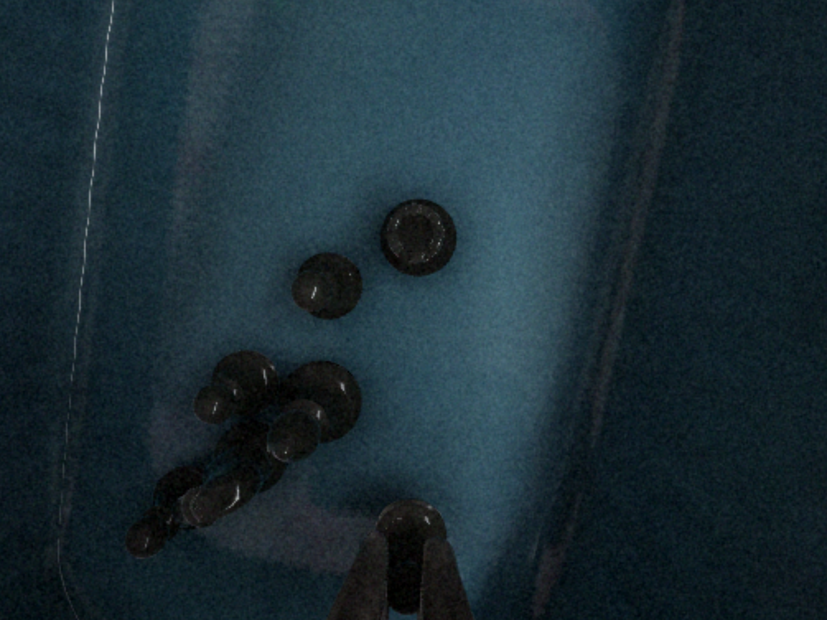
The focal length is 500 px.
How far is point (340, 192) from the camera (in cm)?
11.9
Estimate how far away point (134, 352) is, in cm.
12.4
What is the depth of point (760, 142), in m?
0.088
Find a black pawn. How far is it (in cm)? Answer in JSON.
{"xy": [234, 389], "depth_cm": 10.9}
